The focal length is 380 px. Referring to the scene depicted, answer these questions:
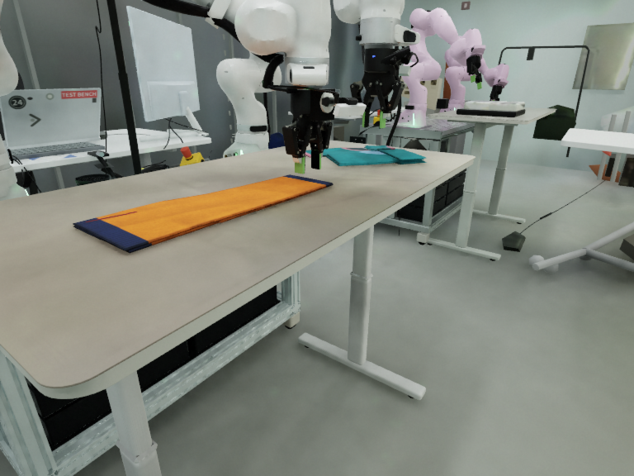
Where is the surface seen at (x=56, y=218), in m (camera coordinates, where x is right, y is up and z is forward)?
(-0.427, 0.032, 0.627)

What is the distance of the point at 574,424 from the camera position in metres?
1.291

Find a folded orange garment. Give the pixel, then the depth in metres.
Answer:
(196, 213), 0.625 metres

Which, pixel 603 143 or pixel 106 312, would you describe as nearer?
pixel 106 312

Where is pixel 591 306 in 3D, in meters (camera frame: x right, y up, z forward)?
(1.418, -0.352, 1.973)

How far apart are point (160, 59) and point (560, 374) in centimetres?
202.0

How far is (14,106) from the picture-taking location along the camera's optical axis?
1.332 m

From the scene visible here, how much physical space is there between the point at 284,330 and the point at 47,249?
1.331m

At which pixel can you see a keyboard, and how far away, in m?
(32, 151), 1.311 m

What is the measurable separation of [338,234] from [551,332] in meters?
1.649

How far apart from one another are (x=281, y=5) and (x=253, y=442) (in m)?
1.201

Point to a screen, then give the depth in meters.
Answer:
(174,47), 1.657 meters

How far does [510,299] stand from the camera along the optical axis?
6.651ft

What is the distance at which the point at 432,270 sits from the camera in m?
2.330

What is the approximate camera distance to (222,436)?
1236 millimetres

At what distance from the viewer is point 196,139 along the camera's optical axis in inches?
67.33

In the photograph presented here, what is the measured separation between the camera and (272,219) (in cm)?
63.0

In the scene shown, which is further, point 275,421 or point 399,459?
point 275,421

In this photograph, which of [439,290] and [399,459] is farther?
[439,290]

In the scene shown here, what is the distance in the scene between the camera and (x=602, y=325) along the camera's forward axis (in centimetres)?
181.9
